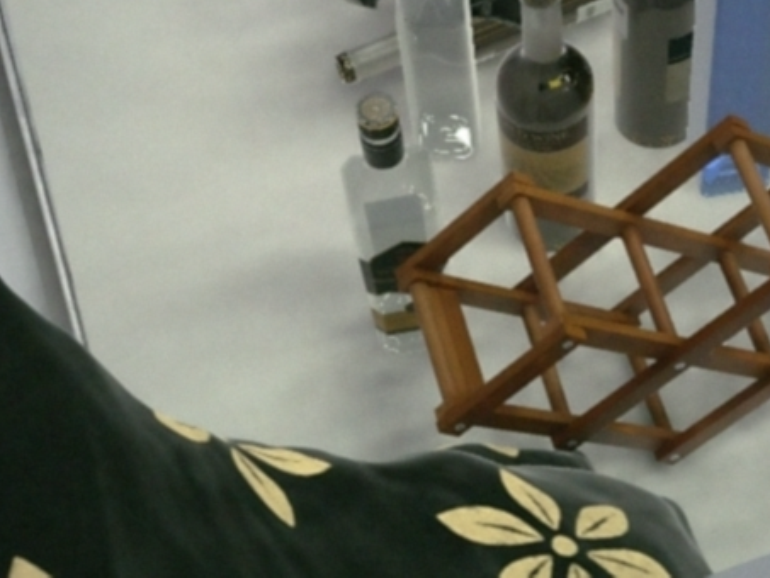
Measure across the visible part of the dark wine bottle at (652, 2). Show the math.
Actual size ≈ 6.6 cm
Edges: (612, 0), (695, 5)
Size in the image = √((695 − 612)² + (5 − 0)²) = 83 px
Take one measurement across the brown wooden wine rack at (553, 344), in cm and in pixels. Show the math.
Actual size ≈ 19.9 cm
Edges: (689, 146), (757, 407)
Size in the image = √((757 − 689)² + (407 − 146)²) = 270 px
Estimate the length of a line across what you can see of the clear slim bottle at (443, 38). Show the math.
Actual size ≈ 5.7 cm
Edges: (399, 43), (472, 36)
Size in the image = √((472 − 399)² + (43 − 36)²) = 73 px
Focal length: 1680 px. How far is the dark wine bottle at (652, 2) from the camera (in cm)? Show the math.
Distance from the camera = focal length × actual size / size in the image = 1680 × 6.6 / 83 = 133.6 cm
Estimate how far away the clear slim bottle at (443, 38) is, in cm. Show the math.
Distance from the camera = focal length × actual size / size in the image = 1680 × 5.7 / 73 = 131.2 cm
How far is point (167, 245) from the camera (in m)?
1.398
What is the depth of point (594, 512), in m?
0.964
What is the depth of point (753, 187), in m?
1.113
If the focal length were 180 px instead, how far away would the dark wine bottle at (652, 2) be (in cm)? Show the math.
Distance from the camera = focal length × actual size / size in the image = 180 × 6.6 / 83 = 14.3 cm
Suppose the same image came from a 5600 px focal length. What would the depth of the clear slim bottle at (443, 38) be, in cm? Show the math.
Distance from the camera = focal length × actual size / size in the image = 5600 × 5.7 / 73 = 437.3 cm
